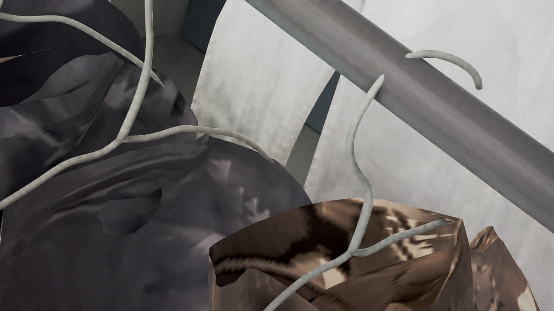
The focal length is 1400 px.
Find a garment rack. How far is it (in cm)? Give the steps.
Position in the image: (450, 105)
Edge pixels: (398, 117), (435, 68)
Size in the image = sqrt((435 - 398)^2 + (117 - 68)^2) = 61 px
True size ≈ 2.2 cm
Depth = focal length * true size / size in the image = 1400 * 2.2 / 61 = 50.5 cm
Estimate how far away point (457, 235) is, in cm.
62.5
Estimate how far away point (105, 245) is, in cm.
66.6
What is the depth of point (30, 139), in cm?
72.1
